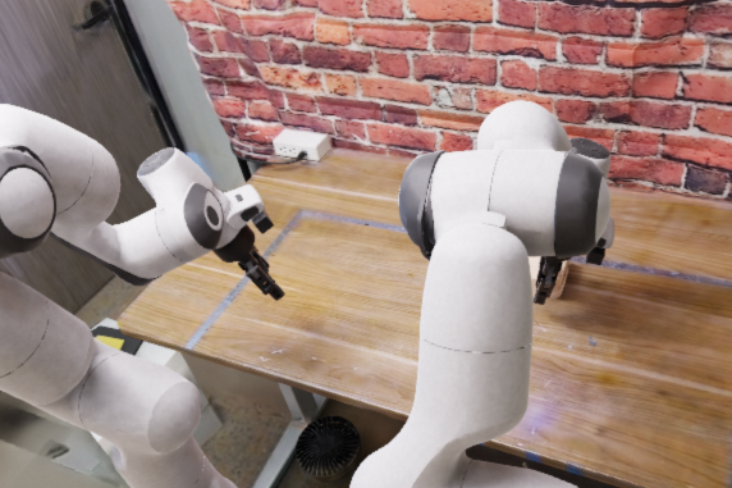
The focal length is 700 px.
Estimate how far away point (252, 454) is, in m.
2.289
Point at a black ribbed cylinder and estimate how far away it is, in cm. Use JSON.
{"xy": [324, 455], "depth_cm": 214.7}
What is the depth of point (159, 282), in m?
1.620
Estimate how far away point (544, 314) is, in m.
1.373
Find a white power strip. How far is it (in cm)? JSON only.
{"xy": [296, 142], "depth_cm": 187.6}
